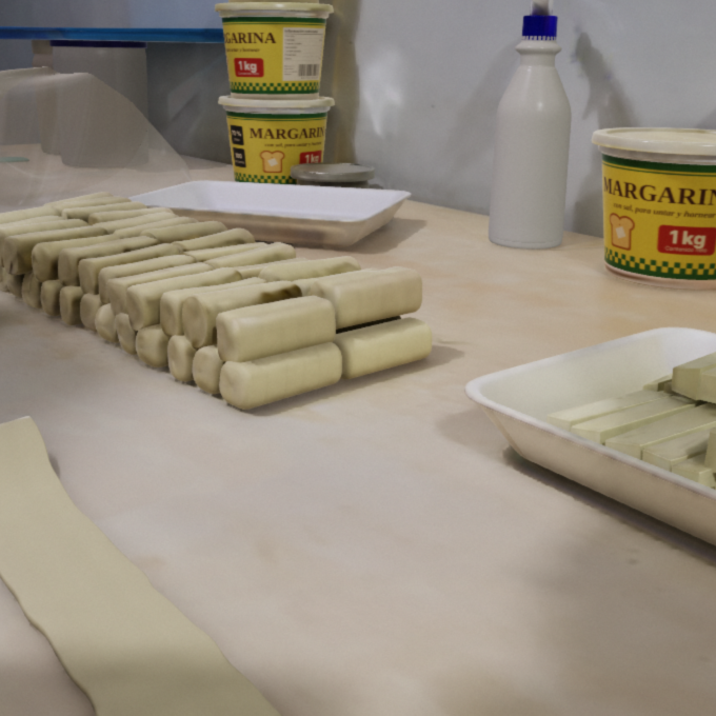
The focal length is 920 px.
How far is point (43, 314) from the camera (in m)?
0.599
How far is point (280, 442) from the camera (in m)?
0.411
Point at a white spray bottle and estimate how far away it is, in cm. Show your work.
Location: (523, 167)
Edge pixels: (524, 248), (539, 35)
Apparent size = sqrt((539 - 524)**2 + (248 - 35)**2) = 214 px
Real size ~ 18.2 cm
Depth = focal length * real size / apparent size = 920 * 18.2 / 214 = 78.2 cm
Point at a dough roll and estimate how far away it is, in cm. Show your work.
Location: (246, 327)
Edge pixels: (216, 340), (334, 316)
Apparent size = sqrt((334 - 216)**2 + (340 - 316)**2) = 120 px
Real size ~ 6.3 cm
Depth = focal length * real size / apparent size = 920 * 6.3 / 120 = 48.3 cm
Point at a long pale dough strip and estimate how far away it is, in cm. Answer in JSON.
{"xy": [97, 640], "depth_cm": 26.7}
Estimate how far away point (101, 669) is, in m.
0.256
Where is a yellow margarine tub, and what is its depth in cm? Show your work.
Location: (691, 221)
Edge pixels: (681, 289), (687, 154)
Apparent size = sqrt((687 - 681)**2 + (289 - 154)**2) = 135 px
Real size ~ 10.1 cm
Depth = focal length * real size / apparent size = 920 * 10.1 / 135 = 68.8 cm
